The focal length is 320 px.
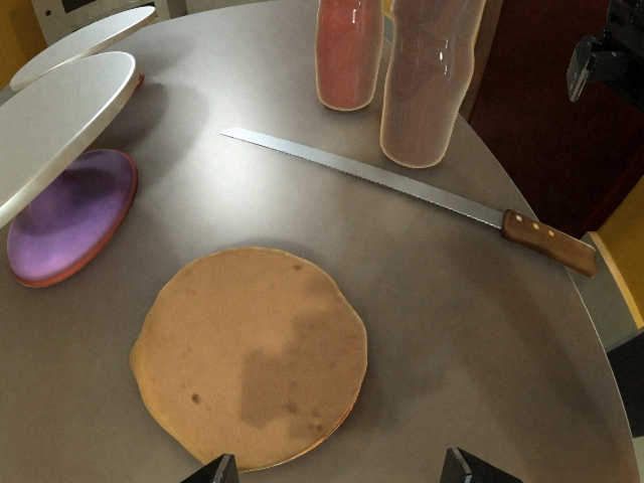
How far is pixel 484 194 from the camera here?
31.6cm

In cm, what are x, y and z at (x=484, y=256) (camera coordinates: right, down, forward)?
(15.1, 1.4, 27.0)

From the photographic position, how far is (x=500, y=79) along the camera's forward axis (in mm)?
990

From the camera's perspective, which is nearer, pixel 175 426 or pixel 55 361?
pixel 175 426

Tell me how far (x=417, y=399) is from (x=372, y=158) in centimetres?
25.2

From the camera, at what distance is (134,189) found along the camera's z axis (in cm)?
31.5

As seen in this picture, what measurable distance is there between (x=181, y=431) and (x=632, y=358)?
0.548m

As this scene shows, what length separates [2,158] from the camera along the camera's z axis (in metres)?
0.167

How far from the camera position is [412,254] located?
0.272m

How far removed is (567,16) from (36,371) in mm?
1330

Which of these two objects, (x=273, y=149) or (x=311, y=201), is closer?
(x=311, y=201)

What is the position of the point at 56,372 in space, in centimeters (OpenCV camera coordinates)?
(-23.8, 11.8, 19.8)

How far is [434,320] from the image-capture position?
23.6cm

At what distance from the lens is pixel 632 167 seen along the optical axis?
1.743 ft

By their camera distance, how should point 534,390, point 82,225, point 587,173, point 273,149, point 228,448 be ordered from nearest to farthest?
point 228,448 → point 534,390 → point 82,225 → point 273,149 → point 587,173

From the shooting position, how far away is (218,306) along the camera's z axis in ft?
0.698

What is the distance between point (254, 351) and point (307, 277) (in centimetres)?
6.5
